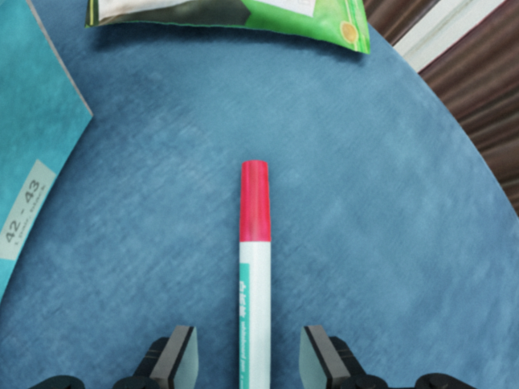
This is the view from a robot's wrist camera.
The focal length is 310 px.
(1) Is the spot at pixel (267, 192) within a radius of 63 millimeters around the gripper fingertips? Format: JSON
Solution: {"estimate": false}
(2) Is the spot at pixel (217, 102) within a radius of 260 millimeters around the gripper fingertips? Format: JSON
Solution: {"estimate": true}
